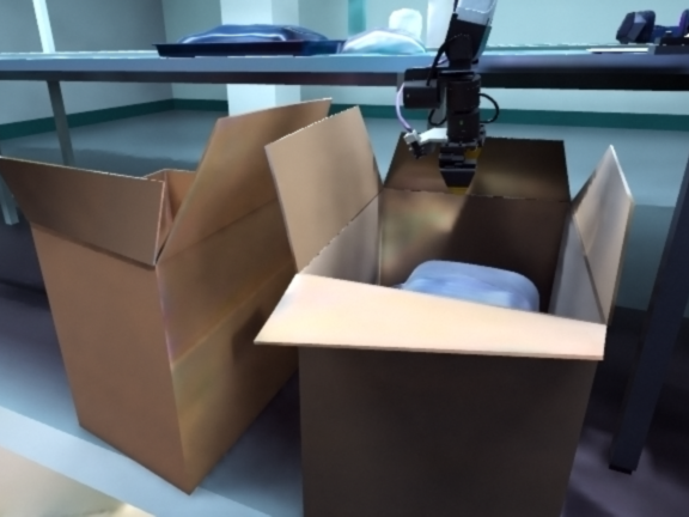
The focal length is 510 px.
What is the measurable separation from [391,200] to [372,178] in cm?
9.1

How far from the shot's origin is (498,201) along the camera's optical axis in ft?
3.549

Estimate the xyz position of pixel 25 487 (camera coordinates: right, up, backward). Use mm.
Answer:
(-609, -438, -924)

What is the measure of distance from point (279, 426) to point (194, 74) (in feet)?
3.885

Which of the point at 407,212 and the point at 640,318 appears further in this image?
the point at 640,318

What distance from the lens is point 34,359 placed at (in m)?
1.310

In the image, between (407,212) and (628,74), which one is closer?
(407,212)

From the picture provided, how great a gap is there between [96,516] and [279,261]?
1.948 feet

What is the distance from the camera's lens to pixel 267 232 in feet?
3.423

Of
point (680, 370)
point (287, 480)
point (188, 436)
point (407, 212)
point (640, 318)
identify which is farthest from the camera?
point (640, 318)

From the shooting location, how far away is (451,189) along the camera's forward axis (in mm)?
926

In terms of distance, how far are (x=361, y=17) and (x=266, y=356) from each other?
96.5cm

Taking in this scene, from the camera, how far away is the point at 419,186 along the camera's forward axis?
1121mm

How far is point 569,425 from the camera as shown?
659mm

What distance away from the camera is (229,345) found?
972mm

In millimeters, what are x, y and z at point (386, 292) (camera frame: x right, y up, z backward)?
(54, -44, -659)

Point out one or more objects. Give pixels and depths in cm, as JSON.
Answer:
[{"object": "white plastic bag", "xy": [379, 42], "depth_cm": 124.2}, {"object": "dark blue tray", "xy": [313, 48], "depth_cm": 116.6}]

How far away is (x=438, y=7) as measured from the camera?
134.4 cm
